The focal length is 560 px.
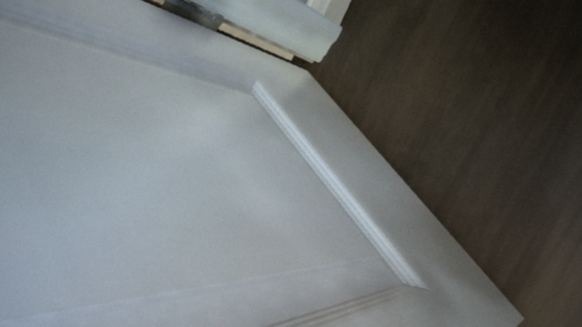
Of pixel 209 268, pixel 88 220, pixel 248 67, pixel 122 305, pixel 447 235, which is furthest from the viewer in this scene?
pixel 447 235

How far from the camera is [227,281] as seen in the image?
12.34 inches

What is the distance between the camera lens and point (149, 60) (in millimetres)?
489

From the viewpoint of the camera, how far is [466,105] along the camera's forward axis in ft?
2.471

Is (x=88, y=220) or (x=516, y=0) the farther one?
(x=516, y=0)

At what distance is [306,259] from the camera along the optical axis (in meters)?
0.397

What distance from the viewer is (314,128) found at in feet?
2.119

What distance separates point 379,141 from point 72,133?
0.558 meters

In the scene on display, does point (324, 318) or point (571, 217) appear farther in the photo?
point (571, 217)

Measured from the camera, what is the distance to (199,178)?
1.239 feet

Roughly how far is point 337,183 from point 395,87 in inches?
11.46

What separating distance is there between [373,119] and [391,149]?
0.053 metres

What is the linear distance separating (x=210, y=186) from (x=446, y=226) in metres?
0.463

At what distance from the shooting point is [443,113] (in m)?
0.769

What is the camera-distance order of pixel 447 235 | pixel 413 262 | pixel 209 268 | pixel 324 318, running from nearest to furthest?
pixel 209 268 → pixel 324 318 → pixel 413 262 → pixel 447 235

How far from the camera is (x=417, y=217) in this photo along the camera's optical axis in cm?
66.7

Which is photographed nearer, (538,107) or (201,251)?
(201,251)

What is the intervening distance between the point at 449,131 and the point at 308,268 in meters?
0.440

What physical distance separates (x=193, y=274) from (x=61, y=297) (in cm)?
8.1

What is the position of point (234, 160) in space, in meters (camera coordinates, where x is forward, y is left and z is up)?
(0.437, 0.044, 0.003)

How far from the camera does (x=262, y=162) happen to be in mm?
472

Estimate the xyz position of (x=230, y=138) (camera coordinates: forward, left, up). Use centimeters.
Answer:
(46.2, 5.0, 2.0)

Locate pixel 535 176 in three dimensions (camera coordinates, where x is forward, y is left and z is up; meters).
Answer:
(0.702, -0.306, -0.017)
